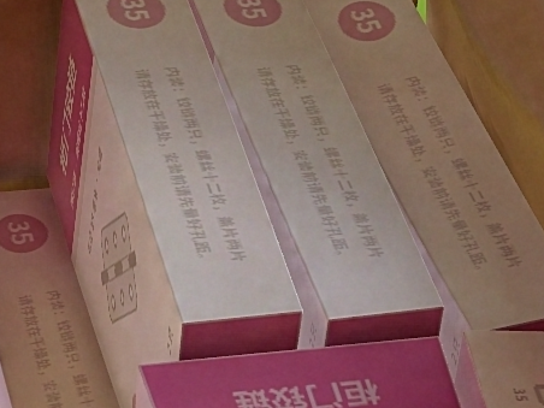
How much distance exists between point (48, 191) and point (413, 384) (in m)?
0.159

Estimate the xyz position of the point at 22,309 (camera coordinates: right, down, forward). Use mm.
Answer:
(-61, 26, 725)

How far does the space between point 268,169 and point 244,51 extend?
0.138ft

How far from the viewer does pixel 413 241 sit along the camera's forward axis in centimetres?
65.9

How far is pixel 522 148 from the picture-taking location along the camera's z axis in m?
0.705

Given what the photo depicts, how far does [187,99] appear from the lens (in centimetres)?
68.8

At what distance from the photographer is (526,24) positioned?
68.1 centimetres

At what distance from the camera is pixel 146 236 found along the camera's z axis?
658mm

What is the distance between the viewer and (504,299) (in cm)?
65.0

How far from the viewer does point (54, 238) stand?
29.33 inches

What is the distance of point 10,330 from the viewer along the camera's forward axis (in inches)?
28.33

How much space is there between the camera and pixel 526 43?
0.683 meters

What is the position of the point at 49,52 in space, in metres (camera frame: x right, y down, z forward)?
(-0.055, -0.038, 0.741)

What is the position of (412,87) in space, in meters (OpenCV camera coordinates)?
(0.033, -0.027, 0.701)
